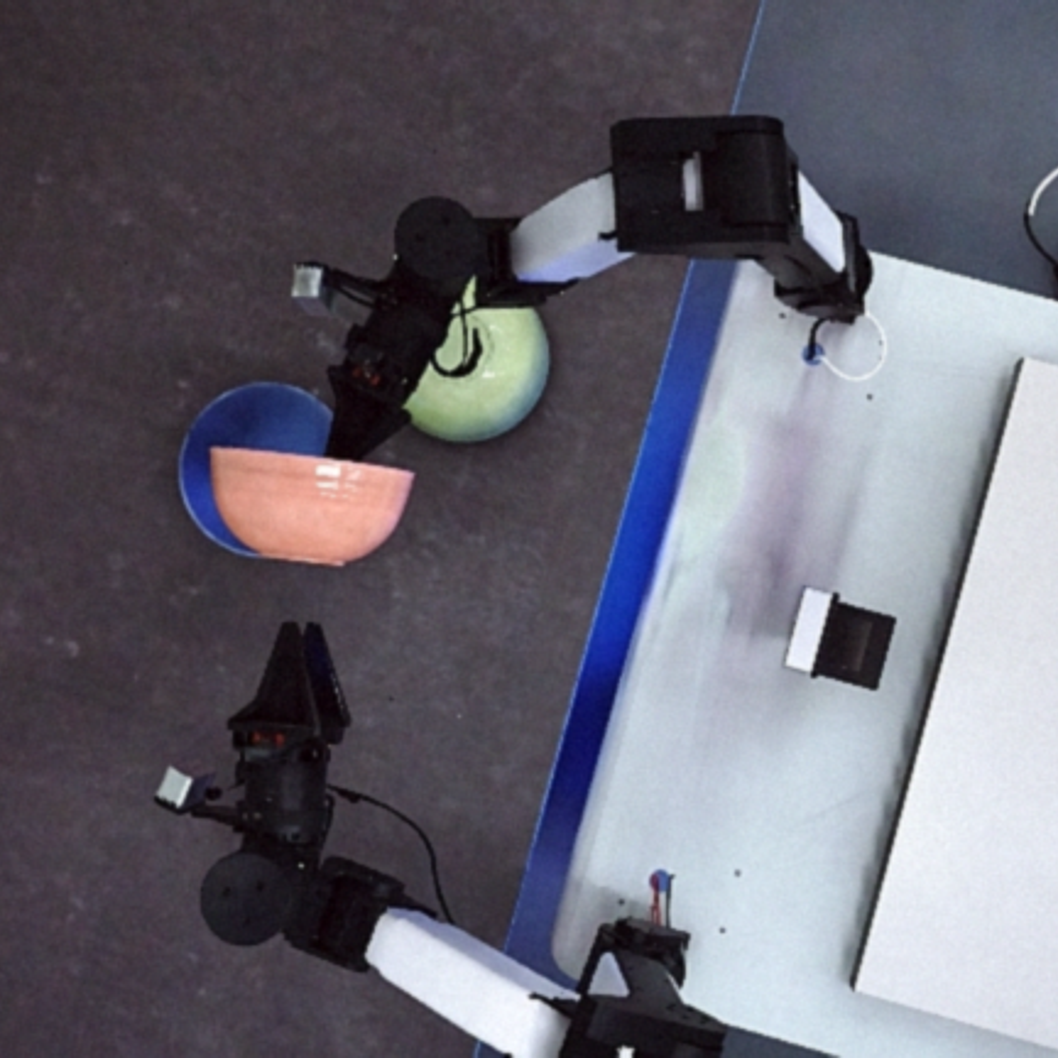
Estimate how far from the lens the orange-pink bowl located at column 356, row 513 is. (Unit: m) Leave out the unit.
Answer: 1.25
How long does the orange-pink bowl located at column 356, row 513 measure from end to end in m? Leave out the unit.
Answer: 0.13
